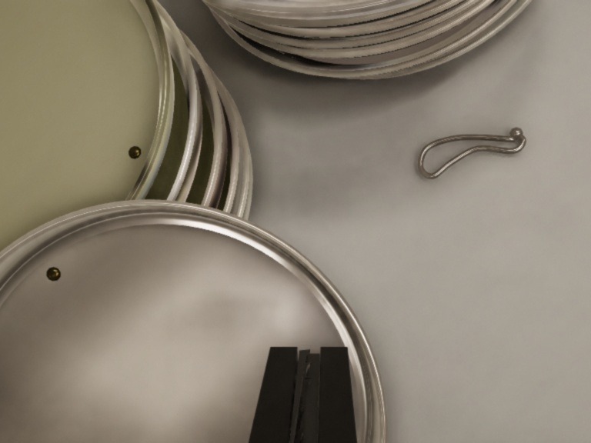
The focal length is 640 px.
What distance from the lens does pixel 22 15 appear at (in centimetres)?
24.3

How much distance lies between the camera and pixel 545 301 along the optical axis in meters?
0.218

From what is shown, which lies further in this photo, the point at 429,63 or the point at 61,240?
the point at 429,63

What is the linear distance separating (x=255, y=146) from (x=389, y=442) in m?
0.130

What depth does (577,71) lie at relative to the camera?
0.785ft

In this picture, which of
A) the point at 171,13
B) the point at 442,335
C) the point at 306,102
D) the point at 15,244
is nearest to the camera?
the point at 15,244

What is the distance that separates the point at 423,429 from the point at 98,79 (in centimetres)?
16.8

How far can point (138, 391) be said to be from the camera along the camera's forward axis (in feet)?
0.699

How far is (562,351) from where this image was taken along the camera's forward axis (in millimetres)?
212

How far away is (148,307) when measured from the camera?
210 millimetres

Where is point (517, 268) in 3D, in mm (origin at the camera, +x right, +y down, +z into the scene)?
(79, 17, 224)

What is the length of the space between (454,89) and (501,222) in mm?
58

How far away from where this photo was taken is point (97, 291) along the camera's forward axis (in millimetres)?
211

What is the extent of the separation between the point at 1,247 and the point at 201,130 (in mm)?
81

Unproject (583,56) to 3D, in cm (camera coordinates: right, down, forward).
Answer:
(11.1, -6.3, 24.0)

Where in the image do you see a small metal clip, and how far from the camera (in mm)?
(519, 132), 235 mm

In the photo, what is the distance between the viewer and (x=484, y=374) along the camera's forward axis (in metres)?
0.217

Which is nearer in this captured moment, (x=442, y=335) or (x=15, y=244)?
(x=15, y=244)
